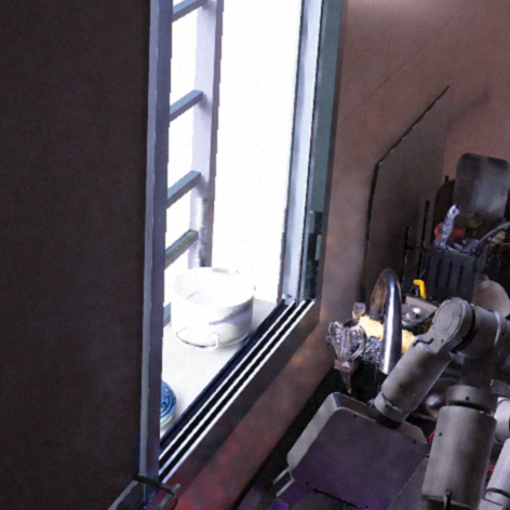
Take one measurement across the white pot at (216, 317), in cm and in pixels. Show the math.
Real size: about 15.8 cm
Edges: (170, 309), (252, 309)
Size in pixels = 252 - 170 = 82 px
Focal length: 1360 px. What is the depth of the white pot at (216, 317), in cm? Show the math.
Depth = focal length * real size / size in pixels = 1360 * 15.8 / 82 = 262.0 cm
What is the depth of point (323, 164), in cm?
256.4
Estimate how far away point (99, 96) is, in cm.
167.7
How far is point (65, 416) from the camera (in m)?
1.790
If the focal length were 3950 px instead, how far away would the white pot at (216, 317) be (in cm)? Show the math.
Depth = focal length * real size / size in pixels = 3950 * 15.8 / 82 = 761.1 cm
